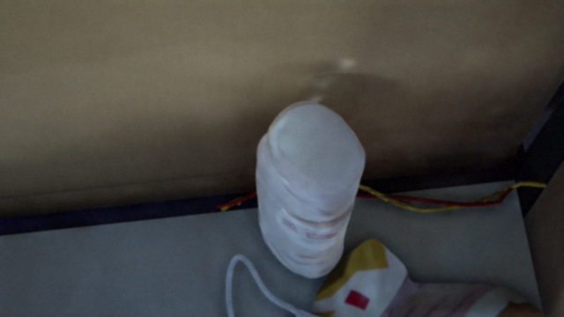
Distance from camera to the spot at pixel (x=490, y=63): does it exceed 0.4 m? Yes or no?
yes
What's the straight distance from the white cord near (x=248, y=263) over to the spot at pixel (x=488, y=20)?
around 0.244 m
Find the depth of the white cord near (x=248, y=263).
around 0.728 m
